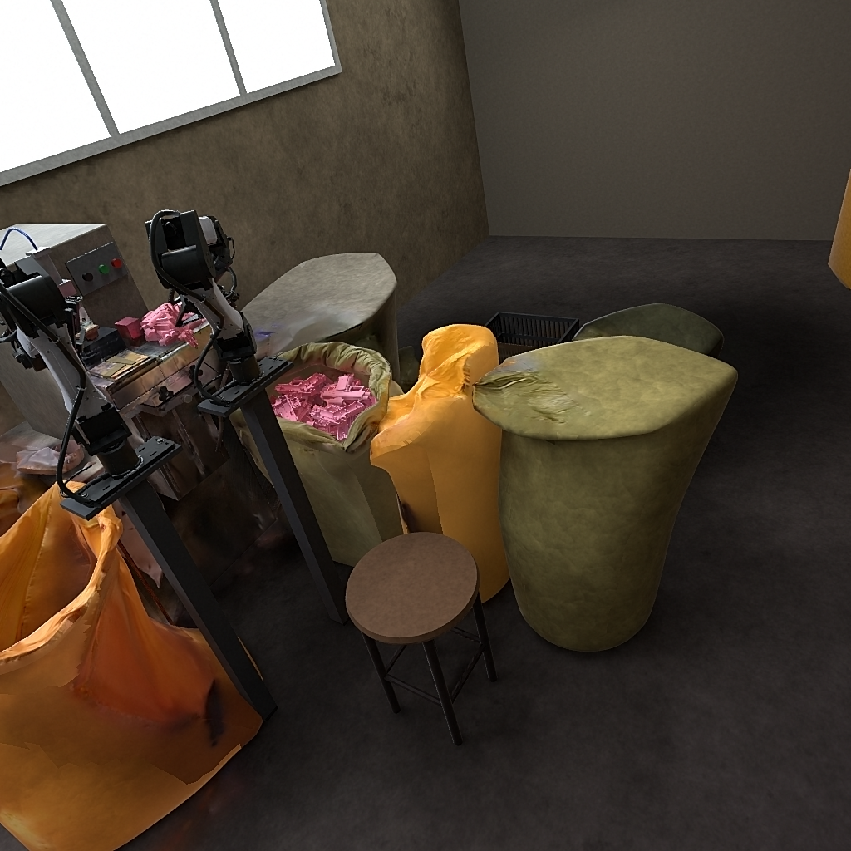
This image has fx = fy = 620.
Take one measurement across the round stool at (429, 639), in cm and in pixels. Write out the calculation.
True size: about 29.6 cm
Edges: (368, 650), (487, 630)
Apparent size = sqrt((487 - 368)^2 + (650 - 630)^2) = 121 px
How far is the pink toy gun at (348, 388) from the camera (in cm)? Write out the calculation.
True size: about 11.7 cm
Edges: (323, 394), (363, 386)
Apparent size = sqrt((363 - 323)^2 + (394 - 386)^2) = 41 px
Distance from the camera = focal length * true size / apparent size = 620 * 11.7 / 41 = 176.9 cm
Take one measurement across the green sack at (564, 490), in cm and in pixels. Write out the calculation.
True size: about 78.1 cm
Edges: (520, 610), (622, 335)
Apparent size = sqrt((622 - 520)^2 + (610 - 335)^2) = 293 px
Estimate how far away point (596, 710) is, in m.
1.54
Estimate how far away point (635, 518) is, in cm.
143.9
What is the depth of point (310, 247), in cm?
306.7
